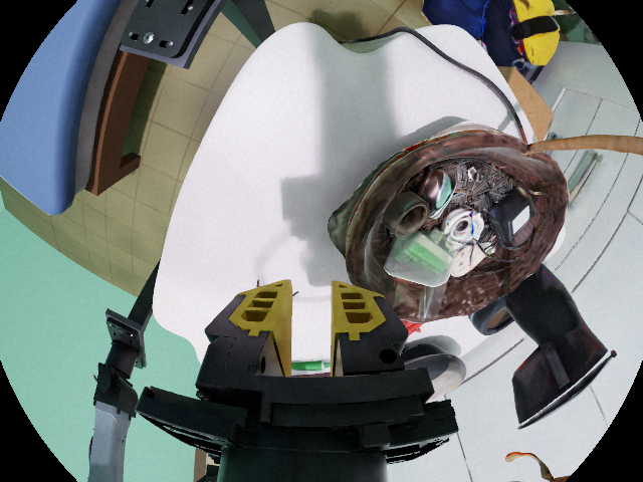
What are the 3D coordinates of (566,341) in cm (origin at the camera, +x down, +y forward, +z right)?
(14.5, 18.4, 35.2)

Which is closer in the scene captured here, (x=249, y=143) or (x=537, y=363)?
(x=249, y=143)

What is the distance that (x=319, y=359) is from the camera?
1.384 feet

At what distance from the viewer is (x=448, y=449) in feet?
1.355

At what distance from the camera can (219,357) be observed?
0.203ft

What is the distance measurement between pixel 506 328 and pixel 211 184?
2.408ft

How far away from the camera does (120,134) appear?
551mm

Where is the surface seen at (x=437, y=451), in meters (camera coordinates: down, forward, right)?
(0.616, 0.434, 0.340)

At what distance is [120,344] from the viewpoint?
31.7 centimetres

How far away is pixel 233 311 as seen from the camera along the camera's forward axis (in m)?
0.092

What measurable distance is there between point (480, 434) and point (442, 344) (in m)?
0.319

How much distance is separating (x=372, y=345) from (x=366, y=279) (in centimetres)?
13.4

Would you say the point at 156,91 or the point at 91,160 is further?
the point at 156,91

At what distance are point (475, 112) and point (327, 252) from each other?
0.231 metres

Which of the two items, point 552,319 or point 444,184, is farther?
point 552,319

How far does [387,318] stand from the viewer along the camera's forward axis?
87 mm

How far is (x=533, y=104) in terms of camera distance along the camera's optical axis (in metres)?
0.367

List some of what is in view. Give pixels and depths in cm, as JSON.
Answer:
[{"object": "long black cord", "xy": [419, 35], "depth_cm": 13.8}, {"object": "translucent green packet", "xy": [410, 252], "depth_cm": 21.6}, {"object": "brown tape roll", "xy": [420, 213], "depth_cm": 21.3}, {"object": "black power adapter", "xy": [510, 221], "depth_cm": 21.4}, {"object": "white ring", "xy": [451, 221], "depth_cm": 22.8}]
